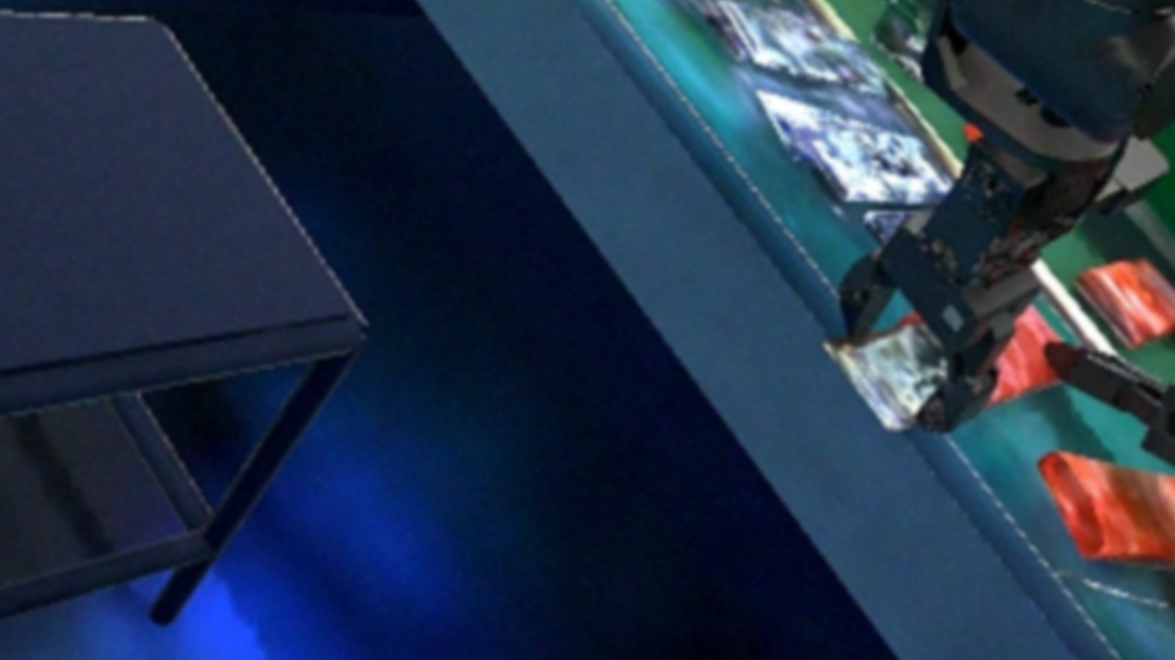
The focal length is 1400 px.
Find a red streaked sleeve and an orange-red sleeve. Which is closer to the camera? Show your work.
Red streaked sleeve: at (1123, 303), depth ≈ 133.5 cm
Orange-red sleeve: at (1089, 507), depth ≈ 107.5 cm
Depths: 107.5 < 133.5
Answer: orange-red sleeve
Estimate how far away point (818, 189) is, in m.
1.129
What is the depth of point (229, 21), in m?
2.001
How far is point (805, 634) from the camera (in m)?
1.947
